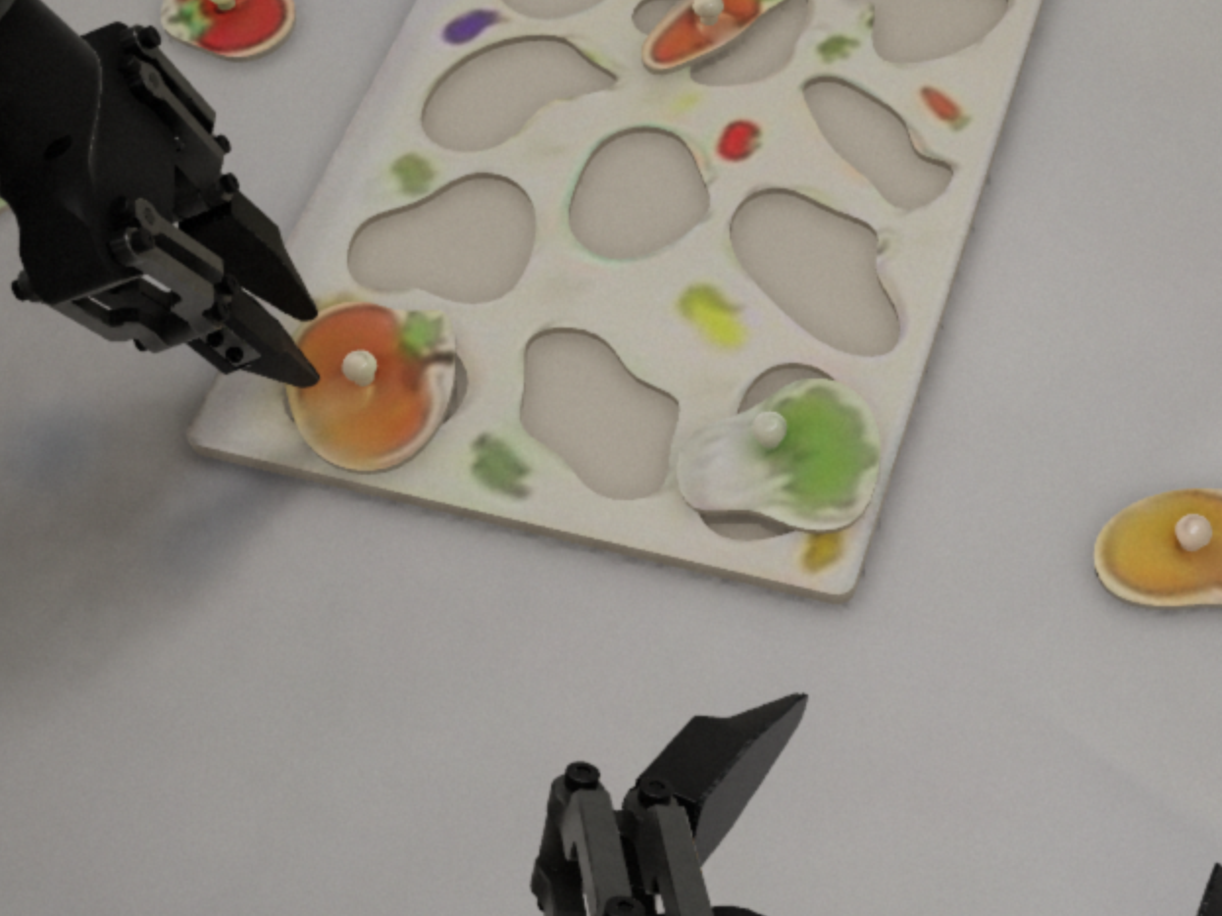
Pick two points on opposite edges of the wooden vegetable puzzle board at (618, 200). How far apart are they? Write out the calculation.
Real span: about 23.7 cm
Edge pixels: (355, 116), (947, 305)
Span in the image = sqrt((947 - 355)^2 + (305 - 116)^2) = 621 px
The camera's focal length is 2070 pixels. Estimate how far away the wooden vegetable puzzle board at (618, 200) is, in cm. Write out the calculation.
Distance = focal length * real span / span in the image = 2070 * 23.7 / 621 = 79.0 cm
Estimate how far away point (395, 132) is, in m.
0.78
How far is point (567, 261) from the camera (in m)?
0.74
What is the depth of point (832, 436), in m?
0.69
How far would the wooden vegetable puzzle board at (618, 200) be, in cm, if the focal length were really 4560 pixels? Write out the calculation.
Distance = focal length * real span / span in the image = 4560 * 23.7 / 621 = 174.0 cm
